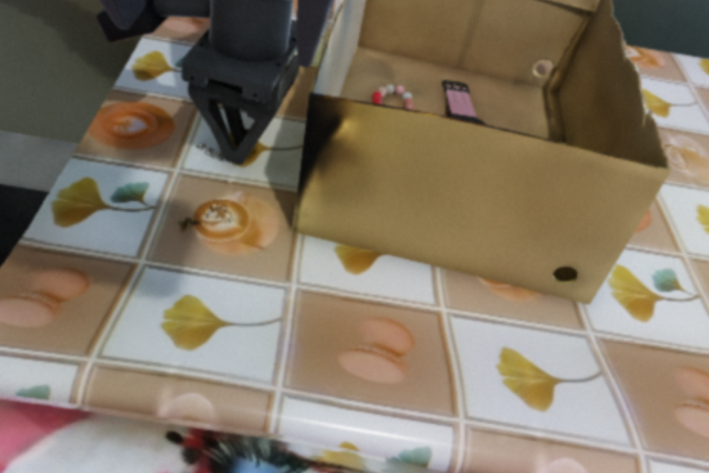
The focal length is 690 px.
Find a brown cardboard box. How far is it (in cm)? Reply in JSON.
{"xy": [583, 205], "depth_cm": 44.5}
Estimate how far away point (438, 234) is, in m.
0.48
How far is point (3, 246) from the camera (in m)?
0.79
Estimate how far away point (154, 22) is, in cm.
49.1
